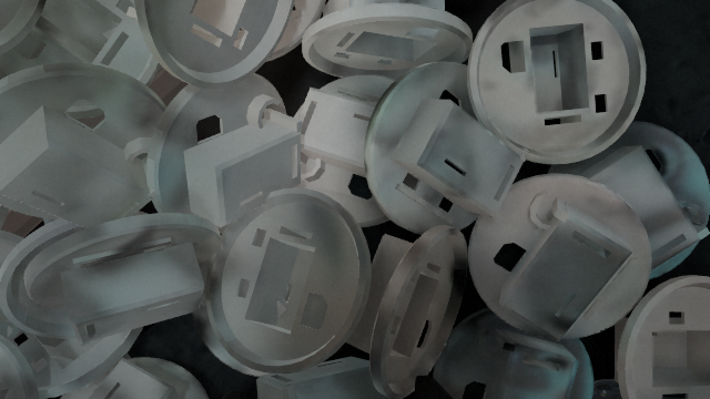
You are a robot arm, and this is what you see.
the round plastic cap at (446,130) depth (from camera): 0.096 m
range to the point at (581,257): 0.099 m
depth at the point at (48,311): 0.112 m
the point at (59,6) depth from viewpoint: 0.109 m
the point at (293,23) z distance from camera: 0.111 m
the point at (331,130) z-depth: 0.111 m
